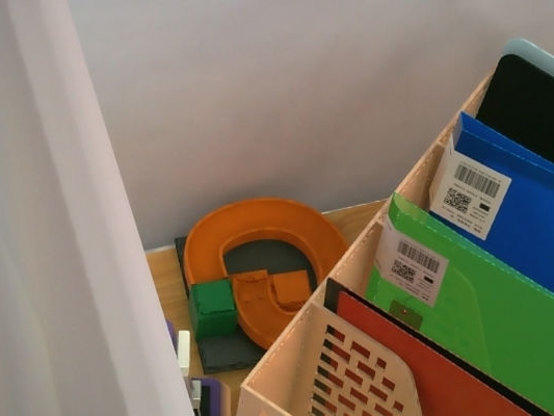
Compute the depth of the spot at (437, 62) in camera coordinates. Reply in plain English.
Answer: As far as I can tell, the spot at (437, 62) is 1.89 m from the camera.
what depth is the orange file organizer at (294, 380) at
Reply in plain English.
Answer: From the lens, the orange file organizer at (294, 380) is about 1.76 m away.
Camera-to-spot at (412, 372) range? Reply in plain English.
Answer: The spot at (412, 372) appears at a camera distance of 1.66 m.
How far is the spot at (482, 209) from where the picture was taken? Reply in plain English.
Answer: The estimated depth of the spot at (482, 209) from the camera is 1.73 m.
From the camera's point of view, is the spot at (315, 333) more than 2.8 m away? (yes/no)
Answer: no
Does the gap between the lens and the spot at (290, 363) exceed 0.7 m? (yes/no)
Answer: yes
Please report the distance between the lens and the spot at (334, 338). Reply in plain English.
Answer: In this image, the depth of the spot at (334, 338) is roughly 1.68 m.
